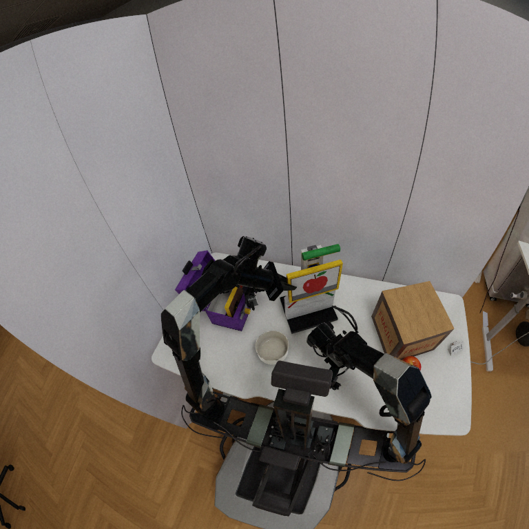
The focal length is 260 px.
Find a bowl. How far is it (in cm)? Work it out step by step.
Pixel: (276, 351)
Edges: (255, 347), (288, 347)
Span in the image = 288 - 255 = 33 px
Actual span ~ 11.3 cm
Depth = focal length * actual span / span in the image = 260 * 11.3 / 33 = 89.0 cm
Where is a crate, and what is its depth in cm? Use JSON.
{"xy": [401, 331], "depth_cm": 68.9}
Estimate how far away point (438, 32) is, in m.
0.338
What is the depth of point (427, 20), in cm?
32.6
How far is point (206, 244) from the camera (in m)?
1.188
